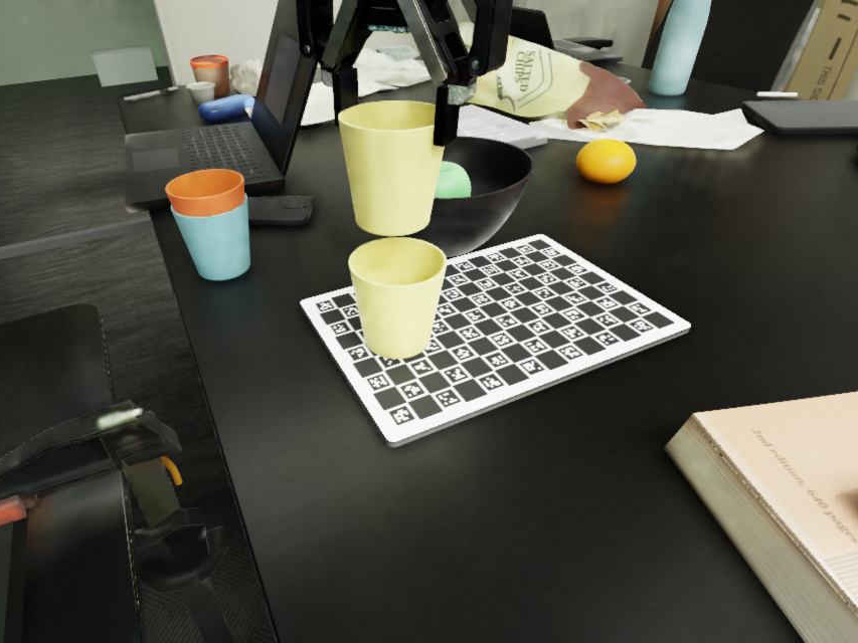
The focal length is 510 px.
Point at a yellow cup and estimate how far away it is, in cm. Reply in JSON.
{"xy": [381, 188], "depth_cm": 35.3}
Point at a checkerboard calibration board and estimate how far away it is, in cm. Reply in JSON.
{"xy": [571, 322], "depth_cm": 46.3}
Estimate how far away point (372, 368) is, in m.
0.42
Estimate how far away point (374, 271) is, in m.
0.44
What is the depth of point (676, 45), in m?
1.01
